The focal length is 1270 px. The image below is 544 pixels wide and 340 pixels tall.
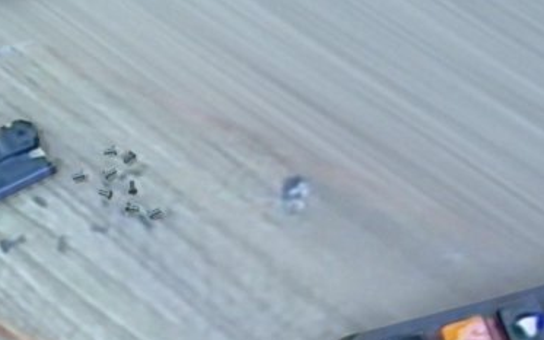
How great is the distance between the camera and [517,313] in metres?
0.310

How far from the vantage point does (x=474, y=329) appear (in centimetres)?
30.8

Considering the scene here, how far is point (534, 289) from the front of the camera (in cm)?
31.6

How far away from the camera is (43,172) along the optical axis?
0.354 m
